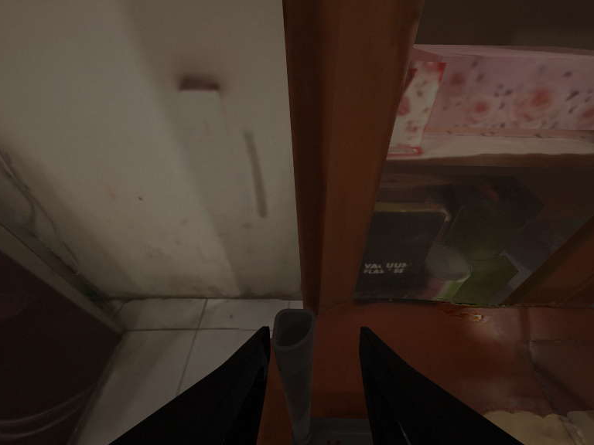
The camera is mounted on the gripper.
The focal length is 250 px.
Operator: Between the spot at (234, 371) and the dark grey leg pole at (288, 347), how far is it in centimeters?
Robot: 1.6 centimetres
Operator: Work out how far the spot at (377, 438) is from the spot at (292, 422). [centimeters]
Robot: 10.5 centimetres
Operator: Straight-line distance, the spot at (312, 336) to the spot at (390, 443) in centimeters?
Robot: 4.1 centimetres
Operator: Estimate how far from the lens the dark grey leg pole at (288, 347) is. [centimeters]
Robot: 7.3 centimetres
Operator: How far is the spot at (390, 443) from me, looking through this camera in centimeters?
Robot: 7.3 centimetres
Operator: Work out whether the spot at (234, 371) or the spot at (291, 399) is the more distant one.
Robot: the spot at (291, 399)
